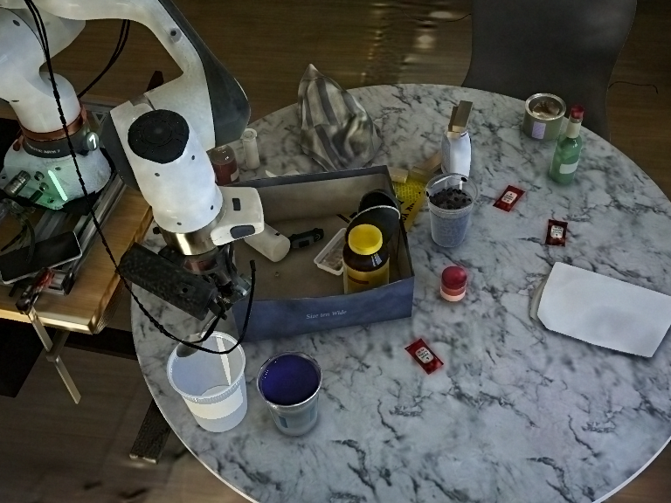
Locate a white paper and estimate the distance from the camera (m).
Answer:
(640, 322), 1.335 m

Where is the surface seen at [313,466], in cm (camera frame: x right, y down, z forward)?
(-3.4, 33.1, 120.9)

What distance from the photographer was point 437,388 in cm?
128.6

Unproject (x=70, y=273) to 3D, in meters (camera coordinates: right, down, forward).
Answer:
(-0.493, 0.041, 1.476)

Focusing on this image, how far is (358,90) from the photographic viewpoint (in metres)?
1.788

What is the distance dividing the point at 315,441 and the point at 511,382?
0.334 m

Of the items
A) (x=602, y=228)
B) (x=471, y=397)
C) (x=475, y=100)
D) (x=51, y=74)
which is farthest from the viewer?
(x=475, y=100)

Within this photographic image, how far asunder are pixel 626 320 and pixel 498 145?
48.8cm

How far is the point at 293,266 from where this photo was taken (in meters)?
1.462

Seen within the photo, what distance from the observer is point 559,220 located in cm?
150.7

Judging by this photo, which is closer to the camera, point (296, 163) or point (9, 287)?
point (9, 287)

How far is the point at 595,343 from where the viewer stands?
131.9 cm

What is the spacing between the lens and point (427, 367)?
1.307 metres

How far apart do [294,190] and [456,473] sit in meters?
0.596

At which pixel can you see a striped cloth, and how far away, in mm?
[349,146], 1604 mm

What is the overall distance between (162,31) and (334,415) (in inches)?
25.30

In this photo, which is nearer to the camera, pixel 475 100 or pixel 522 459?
pixel 522 459

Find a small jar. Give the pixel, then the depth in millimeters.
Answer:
(455, 282), 1355 millimeters

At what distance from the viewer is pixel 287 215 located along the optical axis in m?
1.526

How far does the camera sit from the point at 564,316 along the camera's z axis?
135.6 cm
